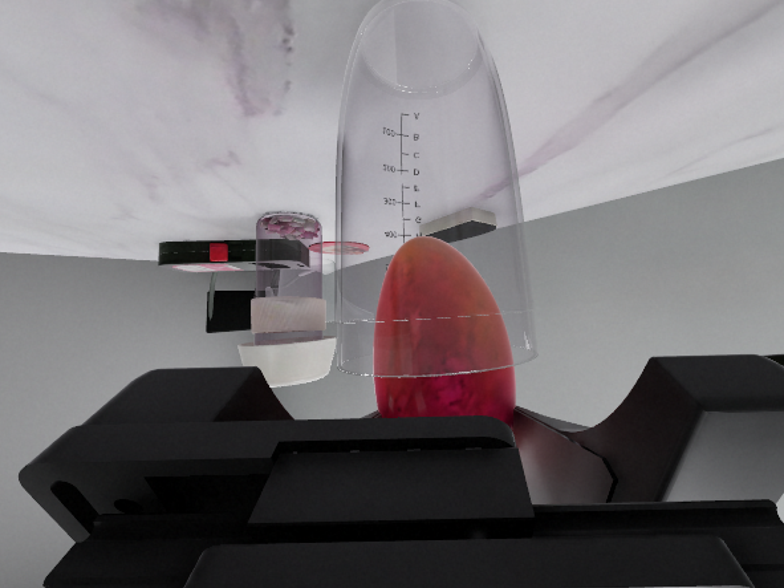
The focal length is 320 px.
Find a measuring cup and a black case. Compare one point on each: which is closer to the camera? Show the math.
Measuring cup: pixel (451, 126), depth ≈ 11.4 cm
Black case: pixel (195, 260), depth ≈ 50.3 cm
Compare the depths: 11.4 < 50.3
Closer: measuring cup
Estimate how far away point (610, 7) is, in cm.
14.8
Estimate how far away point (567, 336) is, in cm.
115.4
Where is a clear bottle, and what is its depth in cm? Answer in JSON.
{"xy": [285, 272], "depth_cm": 38.3}
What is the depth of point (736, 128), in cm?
26.4
